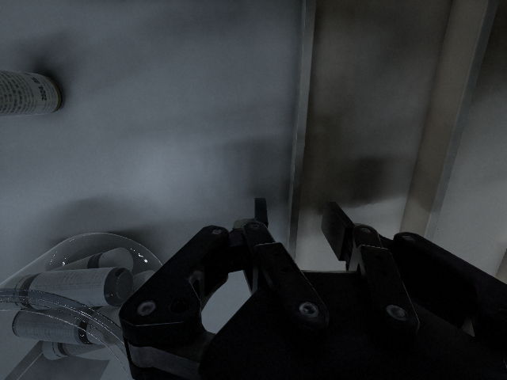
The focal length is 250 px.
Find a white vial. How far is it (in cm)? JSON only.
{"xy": [28, 87], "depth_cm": 13.6}
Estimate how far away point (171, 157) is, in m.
0.175
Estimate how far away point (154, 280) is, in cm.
8.7
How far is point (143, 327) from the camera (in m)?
0.071
